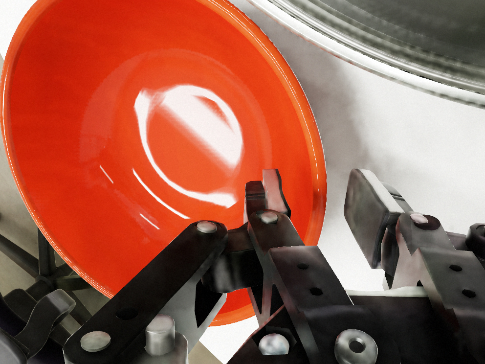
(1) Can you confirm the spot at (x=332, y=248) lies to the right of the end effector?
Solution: yes
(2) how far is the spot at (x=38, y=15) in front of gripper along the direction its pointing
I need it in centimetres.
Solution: 3.7 cm
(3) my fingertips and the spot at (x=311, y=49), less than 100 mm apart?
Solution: yes
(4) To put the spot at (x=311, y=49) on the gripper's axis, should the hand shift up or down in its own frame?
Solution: up
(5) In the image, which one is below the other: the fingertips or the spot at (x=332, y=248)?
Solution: the spot at (x=332, y=248)
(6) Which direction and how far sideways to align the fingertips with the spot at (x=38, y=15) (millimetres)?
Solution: left: 110 mm
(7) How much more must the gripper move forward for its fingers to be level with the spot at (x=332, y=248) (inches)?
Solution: 1.5 in
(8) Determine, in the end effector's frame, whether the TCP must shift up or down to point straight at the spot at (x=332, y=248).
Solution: down
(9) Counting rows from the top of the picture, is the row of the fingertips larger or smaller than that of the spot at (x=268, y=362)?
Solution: smaller
